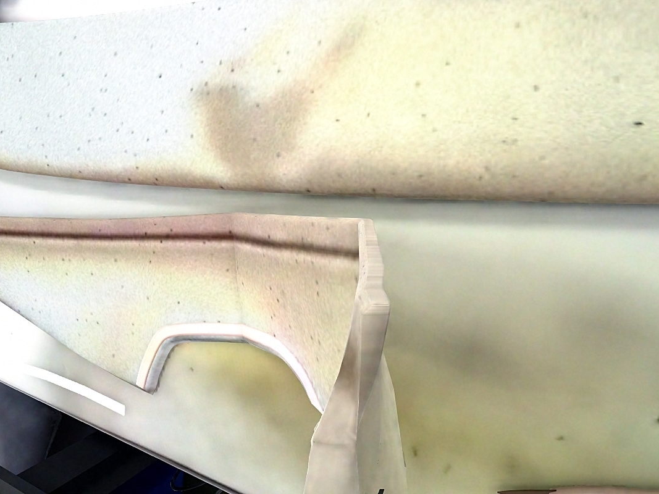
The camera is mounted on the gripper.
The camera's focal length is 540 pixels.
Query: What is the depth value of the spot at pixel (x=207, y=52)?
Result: From the viewpoint of this photo, the spot at pixel (x=207, y=52) is 13.8 inches away.
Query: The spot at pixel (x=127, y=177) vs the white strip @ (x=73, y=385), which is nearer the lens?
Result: Of the spot at pixel (x=127, y=177) and the white strip @ (x=73, y=385), the camera is closer to the spot at pixel (x=127, y=177).
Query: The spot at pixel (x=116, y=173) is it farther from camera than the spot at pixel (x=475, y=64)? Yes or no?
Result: yes
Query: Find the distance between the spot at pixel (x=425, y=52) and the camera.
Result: Looking through the camera, the spot at pixel (x=425, y=52) is about 11.3 inches away.
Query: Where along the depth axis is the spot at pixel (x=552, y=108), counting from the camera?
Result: The spot at pixel (x=552, y=108) sits 10.2 inches from the camera.
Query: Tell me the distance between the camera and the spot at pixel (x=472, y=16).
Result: Measured from the camera, the spot at pixel (x=472, y=16) is 10.8 inches away.
